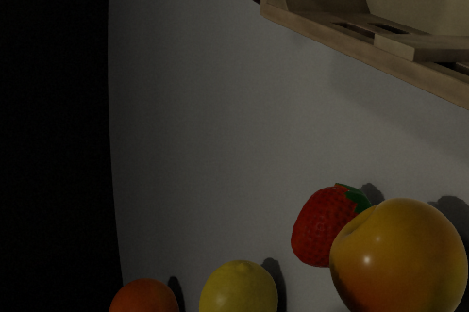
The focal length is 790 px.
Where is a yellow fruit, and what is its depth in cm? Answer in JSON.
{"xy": [412, 265], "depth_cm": 32.4}
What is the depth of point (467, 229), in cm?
35.6
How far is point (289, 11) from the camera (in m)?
0.41
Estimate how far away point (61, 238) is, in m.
1.30
